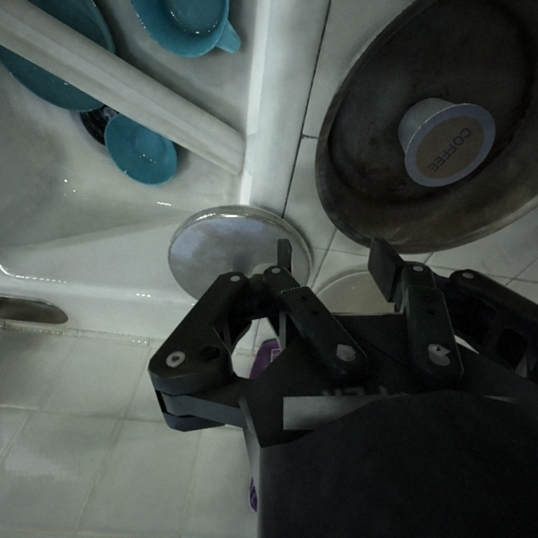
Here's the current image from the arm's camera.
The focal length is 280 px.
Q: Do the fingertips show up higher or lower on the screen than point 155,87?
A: lower
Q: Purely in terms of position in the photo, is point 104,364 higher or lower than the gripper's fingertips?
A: lower
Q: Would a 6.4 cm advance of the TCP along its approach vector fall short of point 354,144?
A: yes
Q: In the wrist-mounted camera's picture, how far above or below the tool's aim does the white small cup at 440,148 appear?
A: 5.6 cm up
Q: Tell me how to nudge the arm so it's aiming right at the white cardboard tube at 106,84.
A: 21.7 cm to the left, 10.3 cm up
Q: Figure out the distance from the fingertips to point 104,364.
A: approx. 41.5 cm
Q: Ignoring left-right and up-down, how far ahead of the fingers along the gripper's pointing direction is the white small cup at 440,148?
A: approx. 3.2 cm
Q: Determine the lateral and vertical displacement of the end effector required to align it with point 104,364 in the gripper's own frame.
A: 29.4 cm to the left, 25.9 cm down
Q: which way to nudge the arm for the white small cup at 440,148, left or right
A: right
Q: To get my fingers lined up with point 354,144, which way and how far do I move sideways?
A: 2.9 cm to the right
